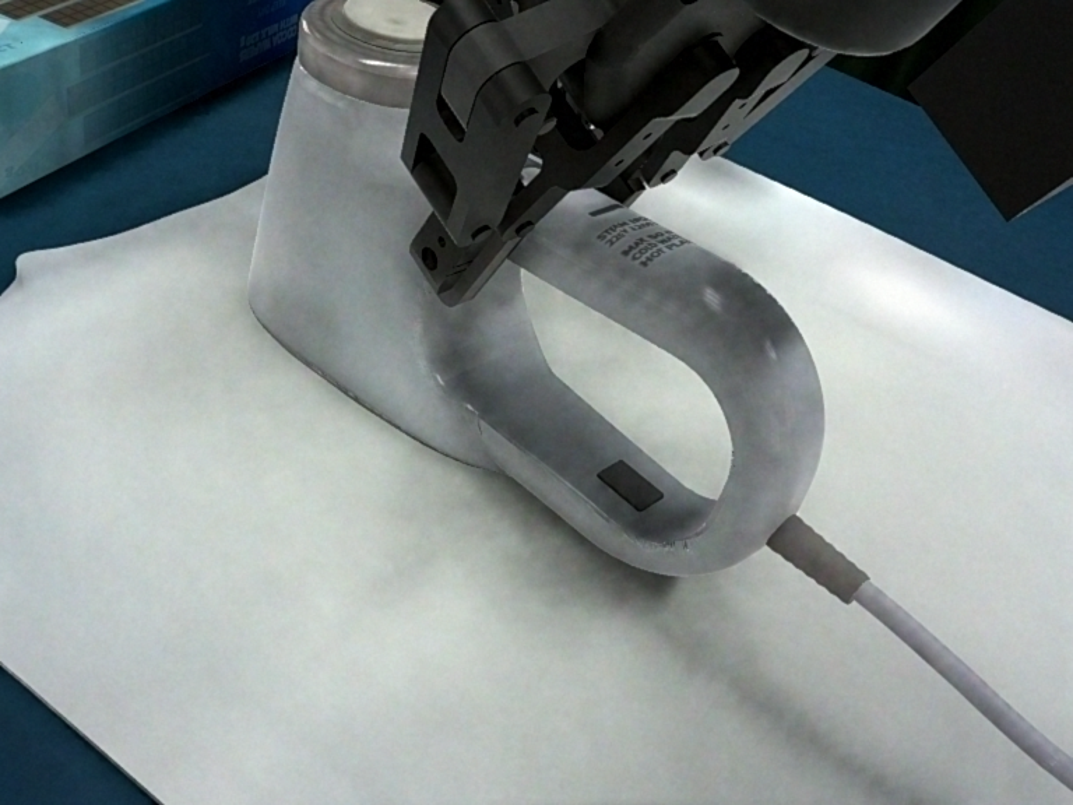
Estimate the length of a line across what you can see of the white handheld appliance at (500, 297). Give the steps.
Physical size ≈ 20.4 cm
Edge pixels: (282, 109), (852, 600)
Apparent size = sqrt((852 - 282)^2 + (600 - 109)^2) = 752 px
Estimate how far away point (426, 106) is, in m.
0.217
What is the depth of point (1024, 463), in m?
0.381
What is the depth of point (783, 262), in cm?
45.9
